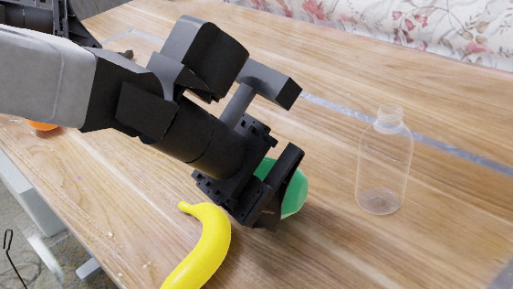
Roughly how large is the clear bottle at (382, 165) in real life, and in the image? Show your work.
Real size ≈ 13.7 cm
Edge pixels: (375, 213), (393, 103)
Apparent size = √((393 − 375)² + (213 − 103)²) = 111 px
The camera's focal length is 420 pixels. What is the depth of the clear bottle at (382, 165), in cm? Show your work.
Distance = focal length × real size ÷ apparent size = 420 × 13.7 ÷ 111 = 51.8 cm
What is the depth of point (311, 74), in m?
0.83
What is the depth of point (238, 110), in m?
0.43
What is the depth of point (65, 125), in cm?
30.9
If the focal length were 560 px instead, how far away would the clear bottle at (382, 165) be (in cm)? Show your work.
Distance = focal length × real size ÷ apparent size = 560 × 13.7 ÷ 111 = 69.1 cm
